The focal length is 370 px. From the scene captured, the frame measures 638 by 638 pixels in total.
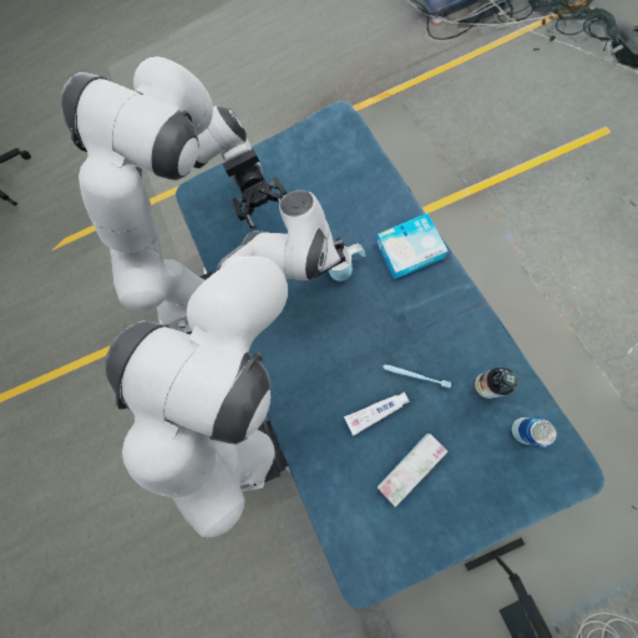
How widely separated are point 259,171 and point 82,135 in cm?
47.6

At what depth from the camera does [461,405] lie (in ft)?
3.244

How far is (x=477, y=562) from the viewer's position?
4.984ft

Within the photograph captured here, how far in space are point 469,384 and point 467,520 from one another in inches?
13.31

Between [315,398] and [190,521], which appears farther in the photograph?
[315,398]

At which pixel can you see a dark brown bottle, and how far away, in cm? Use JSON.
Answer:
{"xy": [484, 388], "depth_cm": 90.0}

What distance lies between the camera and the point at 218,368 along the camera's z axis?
447 mm

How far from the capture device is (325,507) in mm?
976

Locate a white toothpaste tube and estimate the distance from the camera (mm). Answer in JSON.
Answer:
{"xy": [371, 418], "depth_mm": 994}

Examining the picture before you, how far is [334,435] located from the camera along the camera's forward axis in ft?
3.348

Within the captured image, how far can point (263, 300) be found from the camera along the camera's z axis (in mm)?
501

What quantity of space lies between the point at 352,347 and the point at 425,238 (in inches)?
15.20

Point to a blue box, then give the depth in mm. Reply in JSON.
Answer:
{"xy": [400, 254], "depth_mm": 1077}

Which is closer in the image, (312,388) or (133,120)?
(133,120)

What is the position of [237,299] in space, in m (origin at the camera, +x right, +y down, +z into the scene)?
(-0.103, -0.024, 0.463)

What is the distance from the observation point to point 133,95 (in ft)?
1.926

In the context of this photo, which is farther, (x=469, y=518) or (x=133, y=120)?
(x=469, y=518)

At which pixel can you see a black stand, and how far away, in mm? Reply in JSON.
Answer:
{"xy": [522, 591], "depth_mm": 1268}

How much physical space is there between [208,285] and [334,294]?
2.252 feet

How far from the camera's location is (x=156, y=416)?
461 millimetres

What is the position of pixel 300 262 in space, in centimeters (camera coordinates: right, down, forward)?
(-3.7, -11.5, 74.3)
